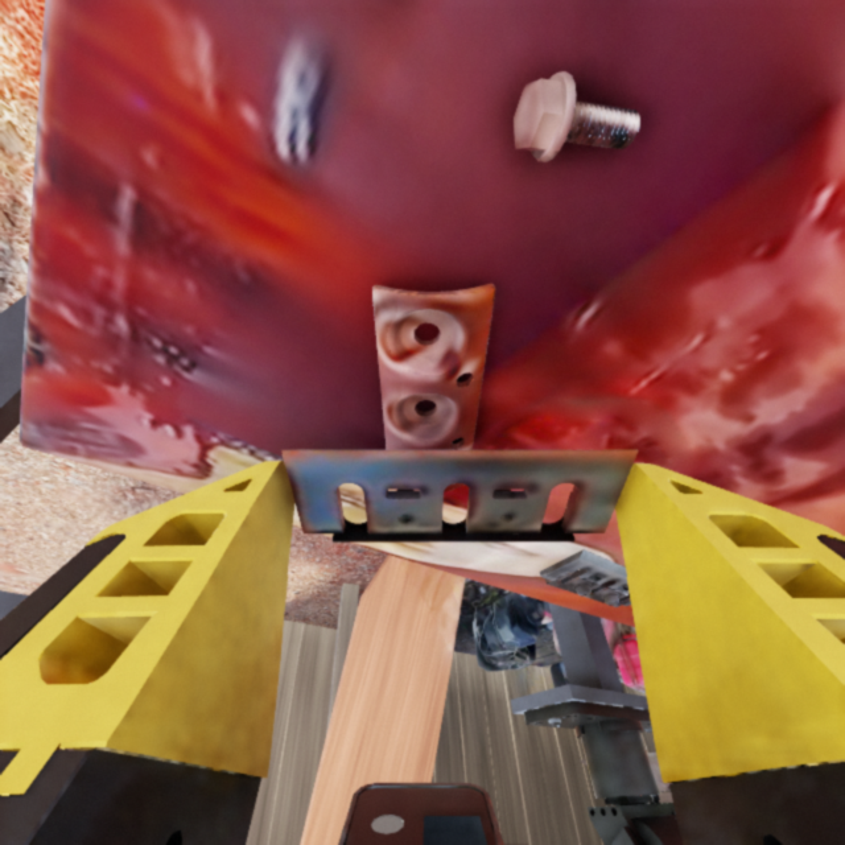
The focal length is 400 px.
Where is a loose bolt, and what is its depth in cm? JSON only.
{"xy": [547, 101], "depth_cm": 6.3}
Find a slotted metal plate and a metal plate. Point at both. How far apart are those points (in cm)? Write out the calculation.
Slotted metal plate: at (605, 481), depth ≈ 9.5 cm
Metal plate: at (454, 347), depth ≈ 10.5 cm
Offset in the image plane ≈ 4.9 cm
Depth offset = 10.5 - 9.5 = 1.0 cm
Distance = √(offset in the image plane² + depth offset²) = √(4.9² + 1.0²) = 5.0 cm
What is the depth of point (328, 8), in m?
0.062
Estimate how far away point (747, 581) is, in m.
0.061
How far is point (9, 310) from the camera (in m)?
0.292
